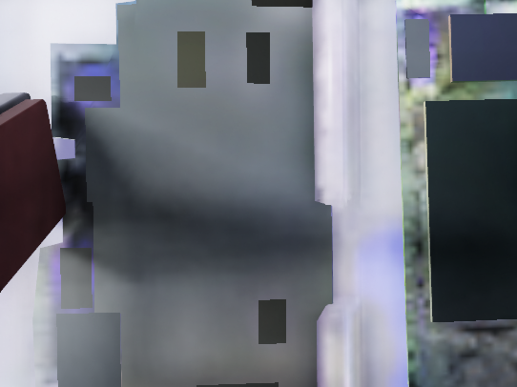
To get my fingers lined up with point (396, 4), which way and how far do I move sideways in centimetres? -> 1.9 cm right
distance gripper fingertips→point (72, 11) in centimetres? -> 4.8 cm
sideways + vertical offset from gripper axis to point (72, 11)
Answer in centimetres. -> 4.2 cm left, 2.2 cm up
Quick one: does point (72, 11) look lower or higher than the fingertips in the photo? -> higher
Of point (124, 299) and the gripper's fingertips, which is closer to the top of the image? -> the gripper's fingertips
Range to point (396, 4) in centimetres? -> 12.0 cm
